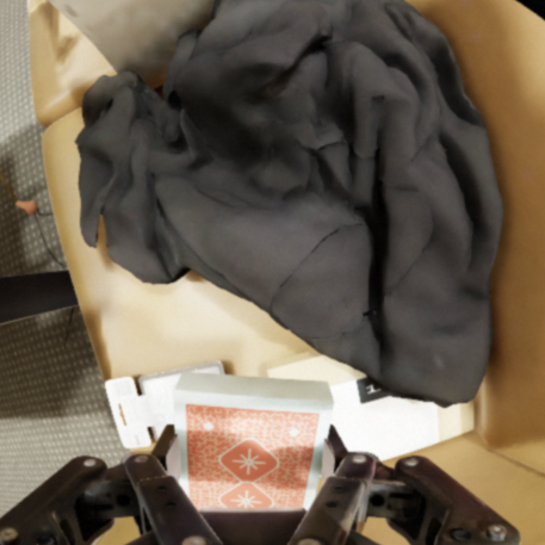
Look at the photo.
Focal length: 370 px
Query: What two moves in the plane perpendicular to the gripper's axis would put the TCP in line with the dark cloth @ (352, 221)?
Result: right 0.086 meters and up 0.129 meters
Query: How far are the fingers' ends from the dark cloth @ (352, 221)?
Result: 0.203 meters
